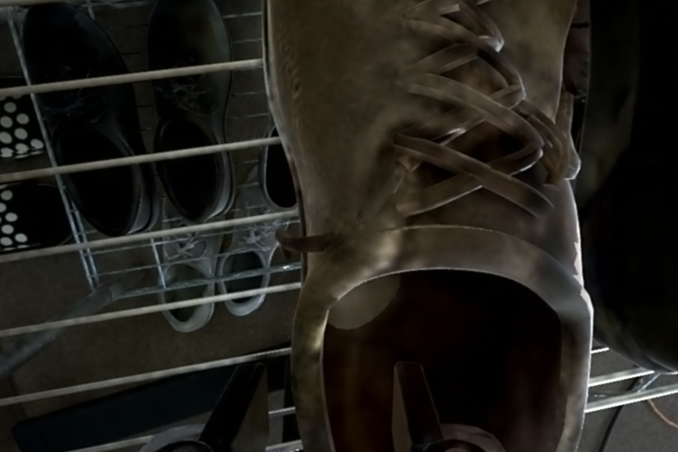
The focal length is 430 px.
Advance the TCP 800 millimetres along its approach direction: would it remain short of the spot at pixel <189, 90>? (Y/N)
N.
what sideways move puts the gripper in line with the spot at pixel <189, 90>? In millimeters, please.
Left 170 millimetres.
State the up/down offset of the spot at pixel <189, 90> from the gripper's pointing line in the end effector's frame. In millimeters, please.
Up 154 millimetres.
